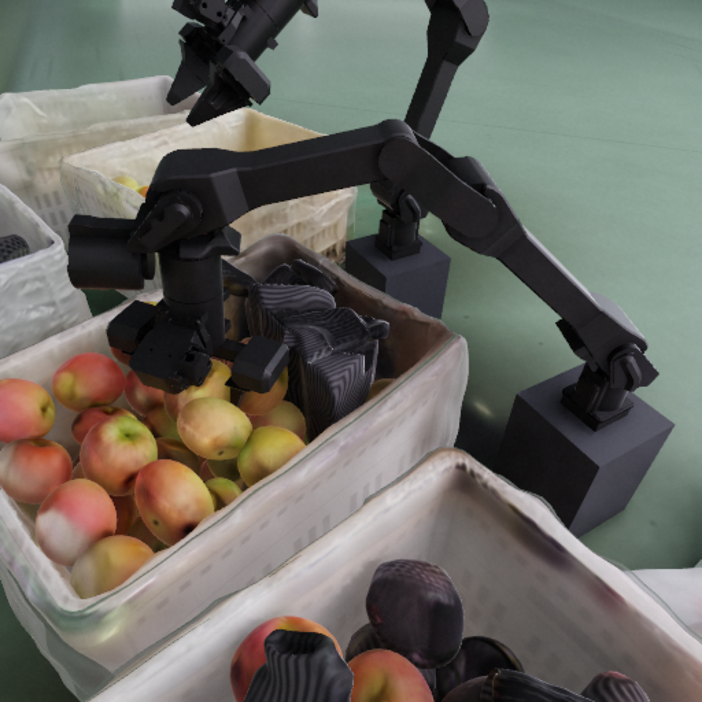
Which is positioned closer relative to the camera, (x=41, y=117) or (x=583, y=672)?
(x=583, y=672)

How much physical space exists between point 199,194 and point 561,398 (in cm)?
52.8

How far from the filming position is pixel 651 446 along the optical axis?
0.708m

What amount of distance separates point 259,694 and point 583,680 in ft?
1.041

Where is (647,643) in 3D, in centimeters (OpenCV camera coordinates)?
(22.3, 22.0, 41.8)

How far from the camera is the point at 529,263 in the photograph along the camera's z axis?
0.542 metres

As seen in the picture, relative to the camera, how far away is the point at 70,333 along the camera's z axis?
65.8cm

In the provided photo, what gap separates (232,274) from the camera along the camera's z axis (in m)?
0.720

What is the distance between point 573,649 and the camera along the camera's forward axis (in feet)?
1.626

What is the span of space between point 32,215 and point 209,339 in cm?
53.3

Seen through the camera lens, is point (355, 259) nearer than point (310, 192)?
No

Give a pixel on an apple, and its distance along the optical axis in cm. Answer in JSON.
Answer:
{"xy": [56, 523], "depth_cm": 47.2}

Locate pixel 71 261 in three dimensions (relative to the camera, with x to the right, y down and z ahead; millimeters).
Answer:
(-243, -78, 483)

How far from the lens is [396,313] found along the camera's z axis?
27.71 inches

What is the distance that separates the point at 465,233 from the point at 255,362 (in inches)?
9.24

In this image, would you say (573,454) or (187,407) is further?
(573,454)

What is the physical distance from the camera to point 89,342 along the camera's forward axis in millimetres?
675

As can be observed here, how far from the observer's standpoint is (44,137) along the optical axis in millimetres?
1172

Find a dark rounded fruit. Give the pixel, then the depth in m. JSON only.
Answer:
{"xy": [410, 614], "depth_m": 0.460}
